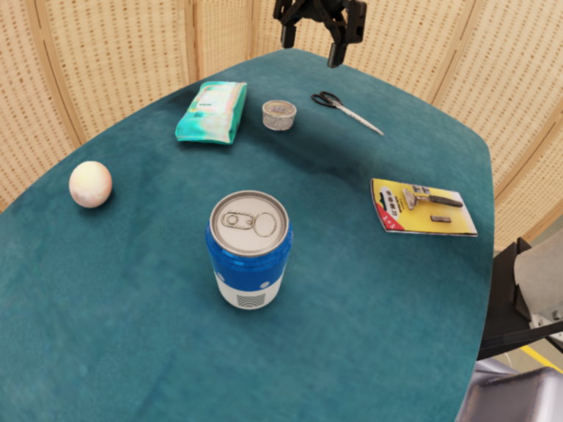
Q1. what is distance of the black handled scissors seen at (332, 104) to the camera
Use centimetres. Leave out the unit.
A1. 51.7

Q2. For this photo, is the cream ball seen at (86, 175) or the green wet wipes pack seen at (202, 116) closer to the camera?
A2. cream ball

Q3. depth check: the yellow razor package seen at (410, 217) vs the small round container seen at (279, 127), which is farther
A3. small round container

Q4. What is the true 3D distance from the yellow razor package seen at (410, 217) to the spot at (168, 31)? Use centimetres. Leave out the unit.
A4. 100.2

